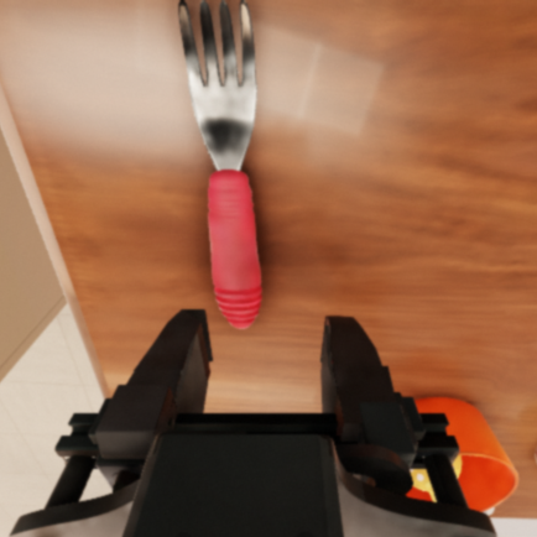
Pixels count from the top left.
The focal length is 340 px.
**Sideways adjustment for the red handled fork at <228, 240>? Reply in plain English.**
I'd say 0.016m left.

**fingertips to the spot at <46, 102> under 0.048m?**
nope

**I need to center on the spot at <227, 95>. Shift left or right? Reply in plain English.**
My answer: left.

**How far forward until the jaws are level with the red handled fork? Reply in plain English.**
Roughly 0.036m ahead of the tips.

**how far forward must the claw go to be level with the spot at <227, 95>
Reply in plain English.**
0.052m in the pointing direction.

